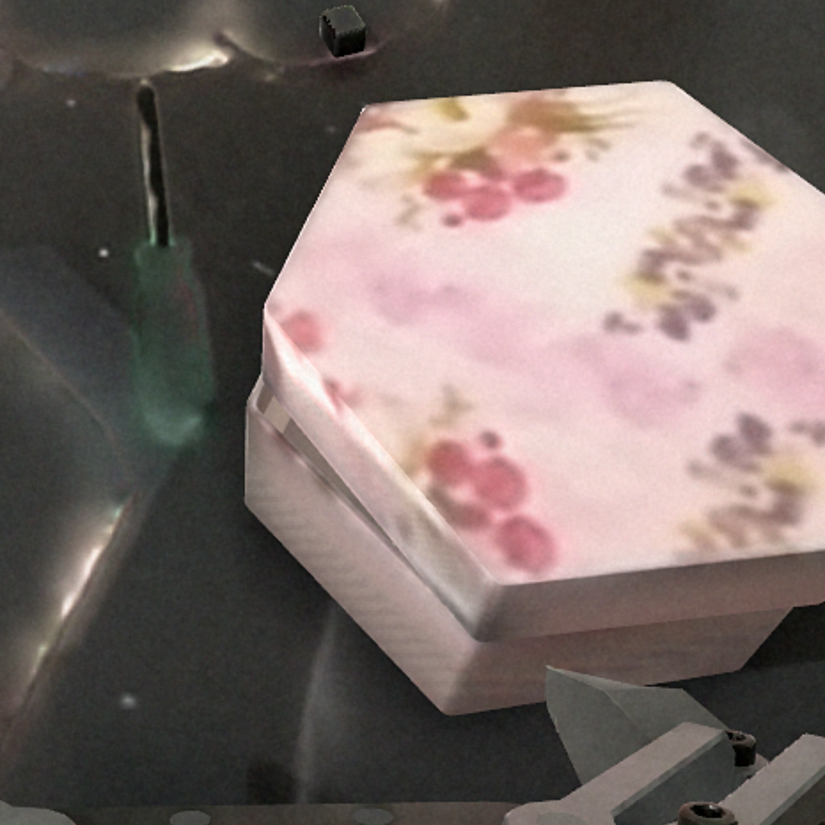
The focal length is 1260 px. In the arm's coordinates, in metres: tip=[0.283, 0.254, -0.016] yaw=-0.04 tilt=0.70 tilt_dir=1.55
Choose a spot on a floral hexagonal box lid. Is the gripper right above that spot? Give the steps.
Floral hexagonal box lid: at (683, 306)
Going straight down, the gripper lands at: (246, 783)
Gap right in the image ≈ 0.099 m
Gap up in the image ≈ 0.083 m
Image right, in the arm's axes = (cos(yaw), sin(yaw)) = (cos(-0.04), sin(-0.04)) = (0.999, -0.040)
Image up, in the arm's axes = (-sin(yaw), cos(yaw)) = (0.040, 0.999)
Move = gap right × image right + gap up × image up = 0.099 × (0.999, -0.040) + 0.083 × (0.040, 0.999) = (0.102, 0.079) m
Goal = tip + move = (0.283, 0.254) + (0.102, 0.079) = (0.385, 0.333) m
Distance to move = √(0.102² + 0.079²) = 0.129 m
Lined up (within 0.02 m)? 0.129 ≥ 0.02, so no
